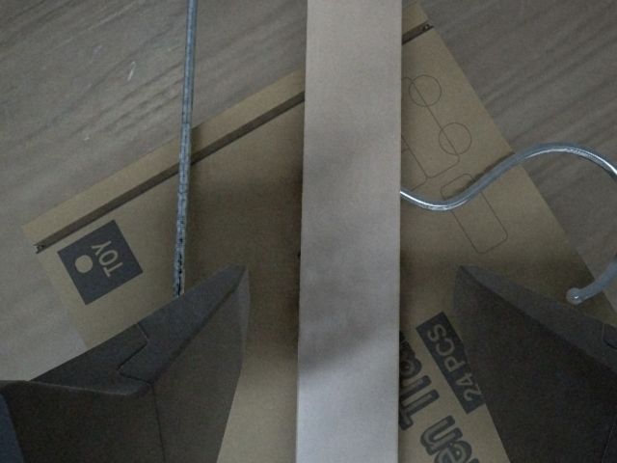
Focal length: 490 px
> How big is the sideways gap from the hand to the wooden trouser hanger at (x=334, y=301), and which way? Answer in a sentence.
The lateral shift required before the jaws line up with the wooden trouser hanger is 0.003 m to the left.
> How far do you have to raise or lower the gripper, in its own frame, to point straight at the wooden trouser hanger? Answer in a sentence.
In the wrist view, the vertical jog that puts the tool tip in line with the wooden trouser hanger is 0.016 m down.
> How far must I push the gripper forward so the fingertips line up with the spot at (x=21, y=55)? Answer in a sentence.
Projected onto the approach axis, the distance from the fingertips to the spot at (x=21, y=55) comes to 0.137 m.
